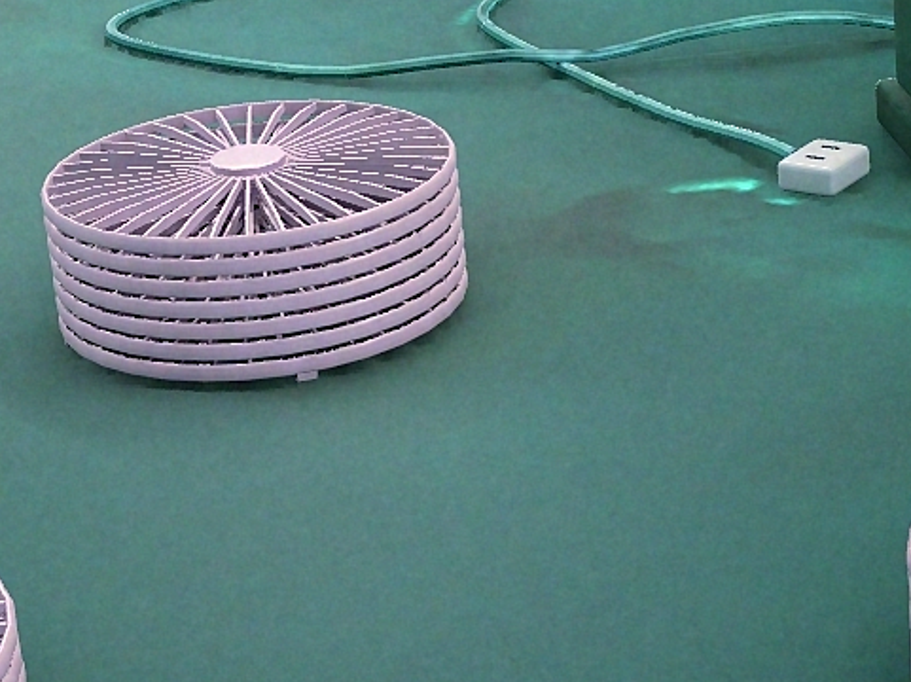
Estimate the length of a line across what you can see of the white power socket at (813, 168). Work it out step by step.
Actual span: about 3.5 cm
Edges: (778, 168), (869, 168)
Apparent span = 869 - 778 = 91 px
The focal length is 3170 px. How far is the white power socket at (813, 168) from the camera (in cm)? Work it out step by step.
Depth = focal length * actual span / apparent span = 3170 * 3.5 / 91 = 121.9 cm
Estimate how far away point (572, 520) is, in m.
0.921
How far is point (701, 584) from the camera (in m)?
0.876
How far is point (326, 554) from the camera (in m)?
0.913
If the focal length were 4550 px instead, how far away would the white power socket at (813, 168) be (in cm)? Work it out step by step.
Depth = focal length * actual span / apparent span = 4550 * 3.5 / 91 = 175.0 cm
